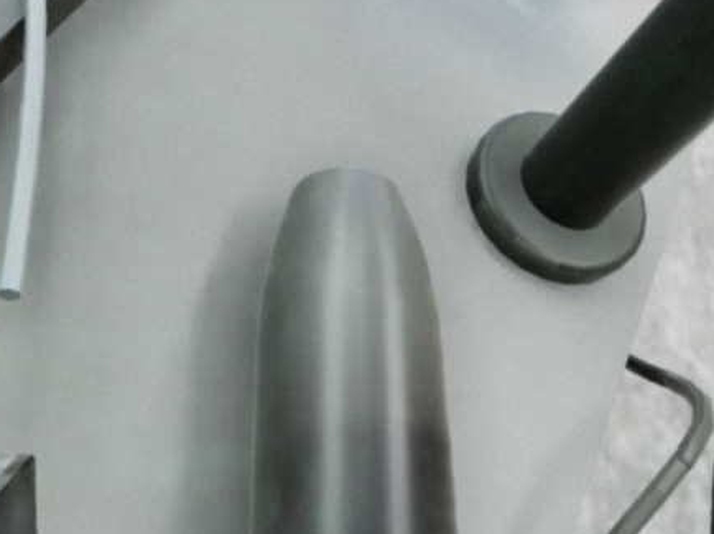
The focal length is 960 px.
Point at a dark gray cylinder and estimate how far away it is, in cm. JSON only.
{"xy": [357, 336], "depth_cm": 18.0}
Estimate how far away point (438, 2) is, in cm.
29.4
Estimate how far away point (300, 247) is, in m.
0.196
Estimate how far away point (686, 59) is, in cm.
19.8
